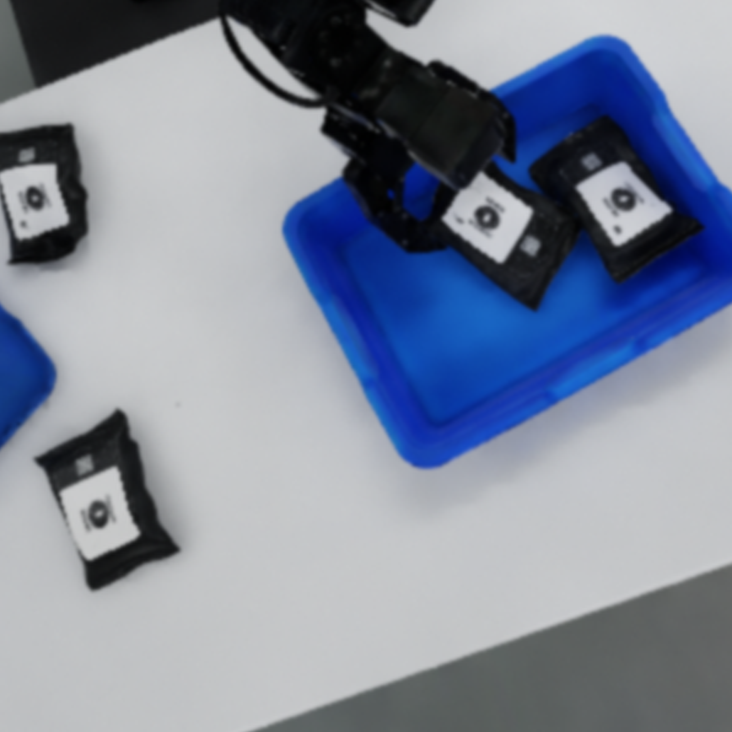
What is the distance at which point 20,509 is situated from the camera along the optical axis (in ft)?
2.570

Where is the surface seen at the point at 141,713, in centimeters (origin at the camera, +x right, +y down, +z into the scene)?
(-18.5, 28.4, 75.5)

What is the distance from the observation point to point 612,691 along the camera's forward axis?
142.1cm

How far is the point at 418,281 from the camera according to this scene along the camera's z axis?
735mm

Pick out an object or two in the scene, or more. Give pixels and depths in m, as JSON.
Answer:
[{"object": "black packet", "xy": [109, 460], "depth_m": 0.741}]

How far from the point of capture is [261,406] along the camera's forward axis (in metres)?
0.754

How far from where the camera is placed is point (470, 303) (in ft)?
2.385

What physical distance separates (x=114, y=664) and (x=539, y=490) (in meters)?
0.387

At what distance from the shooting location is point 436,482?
72.6cm

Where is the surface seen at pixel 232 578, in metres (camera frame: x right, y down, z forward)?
(-0.112, 0.175, 0.749)

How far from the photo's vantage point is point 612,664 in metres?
1.423

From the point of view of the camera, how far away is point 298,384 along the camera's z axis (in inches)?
29.52

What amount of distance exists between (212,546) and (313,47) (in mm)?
456
